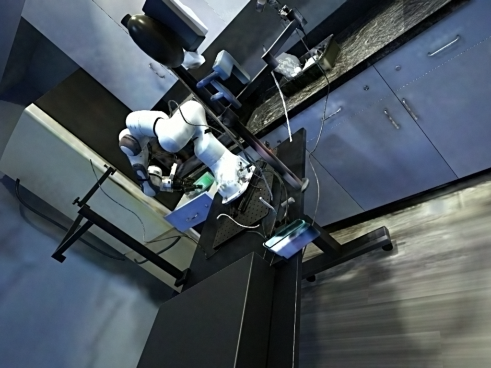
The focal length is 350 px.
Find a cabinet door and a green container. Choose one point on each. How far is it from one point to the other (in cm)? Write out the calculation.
Cabinet door: pixel (360, 149), depth ≈ 168.0 cm
Green container: pixel (207, 177), depth ≈ 202.2 cm
Offset in the image plane ≈ 79.0 cm
Depth offset = 202.2 − 168.0 = 34.2 cm
Total distance = √(offset in the image plane² + depth offset²) = √(79.0² + 34.2²) = 86.1 cm
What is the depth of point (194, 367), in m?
0.808
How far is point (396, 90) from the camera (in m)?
1.431
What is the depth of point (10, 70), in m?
2.533
